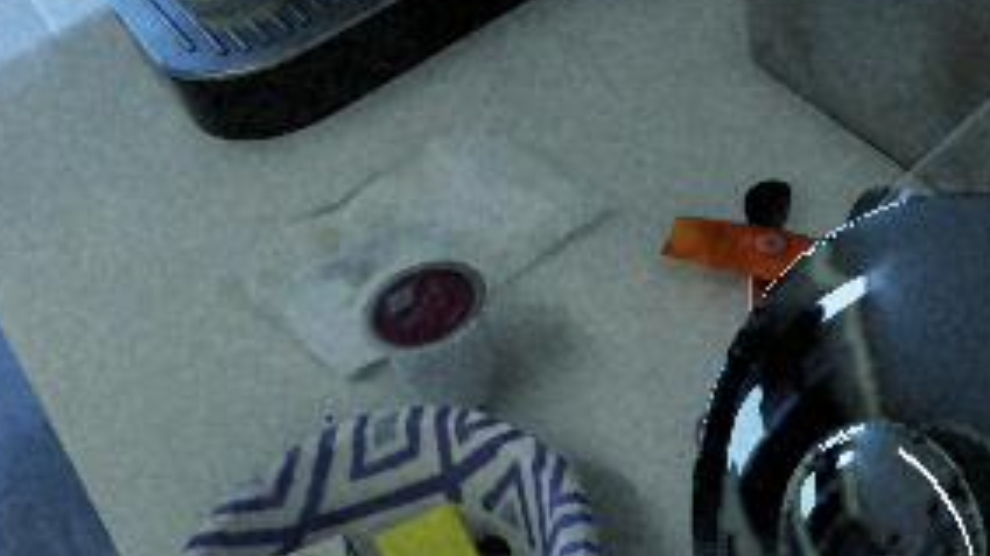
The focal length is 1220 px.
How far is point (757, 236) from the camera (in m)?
0.494
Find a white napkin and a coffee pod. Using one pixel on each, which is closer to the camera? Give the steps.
White napkin: at (498, 187), depth: about 56.5 cm
Coffee pod: at (425, 316), depth: about 46.1 cm
Depths: 46.1 < 56.5
Answer: coffee pod
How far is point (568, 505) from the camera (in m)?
0.404
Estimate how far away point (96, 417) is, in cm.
53.5
